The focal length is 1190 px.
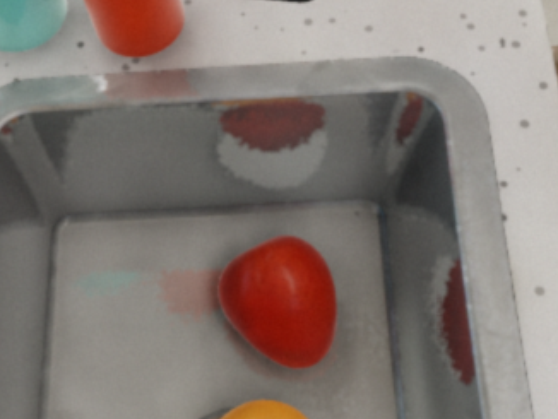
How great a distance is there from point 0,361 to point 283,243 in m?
0.107

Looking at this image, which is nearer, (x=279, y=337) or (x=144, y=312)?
(x=279, y=337)

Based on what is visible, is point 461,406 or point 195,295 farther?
point 195,295

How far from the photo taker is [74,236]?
474mm

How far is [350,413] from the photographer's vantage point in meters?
0.437

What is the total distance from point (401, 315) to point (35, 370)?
0.443 feet

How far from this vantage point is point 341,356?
1.465 ft

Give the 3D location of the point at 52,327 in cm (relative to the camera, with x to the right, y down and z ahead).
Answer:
(-8.7, 4.5, 45.6)

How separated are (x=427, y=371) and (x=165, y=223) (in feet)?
0.404

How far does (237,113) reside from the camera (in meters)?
0.428

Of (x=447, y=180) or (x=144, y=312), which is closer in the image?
(x=447, y=180)

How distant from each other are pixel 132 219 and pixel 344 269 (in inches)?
3.40

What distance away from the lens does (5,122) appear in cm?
42.2

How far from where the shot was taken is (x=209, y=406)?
440 millimetres

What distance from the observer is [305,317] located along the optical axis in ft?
1.394

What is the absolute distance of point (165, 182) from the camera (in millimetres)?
461

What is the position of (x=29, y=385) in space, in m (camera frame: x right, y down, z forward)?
(-0.090, 0.064, 0.431)
